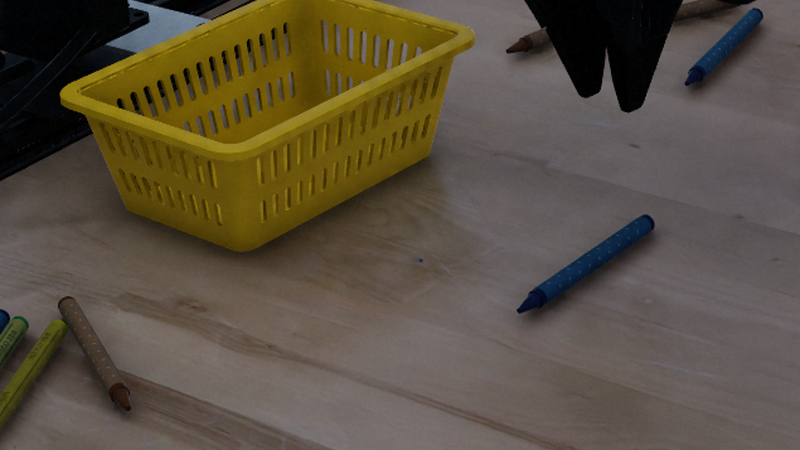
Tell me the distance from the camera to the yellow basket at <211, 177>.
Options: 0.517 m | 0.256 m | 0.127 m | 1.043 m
1.043 m
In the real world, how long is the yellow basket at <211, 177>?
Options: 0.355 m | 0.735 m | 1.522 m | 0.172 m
0.172 m
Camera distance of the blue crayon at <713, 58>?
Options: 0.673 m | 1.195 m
1.195 m
